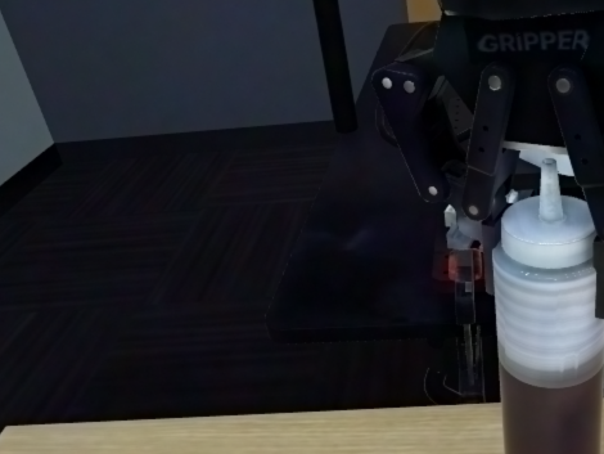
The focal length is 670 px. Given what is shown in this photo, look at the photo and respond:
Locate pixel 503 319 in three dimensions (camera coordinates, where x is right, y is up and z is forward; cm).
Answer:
(8.5, -3.9, 27.4)

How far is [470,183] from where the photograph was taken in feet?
0.850

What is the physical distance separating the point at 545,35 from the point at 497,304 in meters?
0.115

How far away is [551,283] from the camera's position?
9.65 inches

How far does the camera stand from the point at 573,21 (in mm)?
206

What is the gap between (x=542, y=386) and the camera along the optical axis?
27.3cm

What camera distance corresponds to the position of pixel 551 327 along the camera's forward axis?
25.5cm

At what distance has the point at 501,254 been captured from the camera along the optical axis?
264 millimetres

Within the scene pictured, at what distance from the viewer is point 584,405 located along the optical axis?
0.277 meters

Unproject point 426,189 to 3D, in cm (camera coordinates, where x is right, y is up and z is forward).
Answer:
(5.2, 1.5, 27.5)

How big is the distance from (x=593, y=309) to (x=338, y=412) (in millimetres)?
318

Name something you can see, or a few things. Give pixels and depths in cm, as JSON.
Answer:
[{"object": "sauce bottle", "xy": [548, 443], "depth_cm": 28.8}]

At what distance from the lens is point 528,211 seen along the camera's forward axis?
0.264m

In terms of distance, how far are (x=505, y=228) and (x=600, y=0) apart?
0.099 m
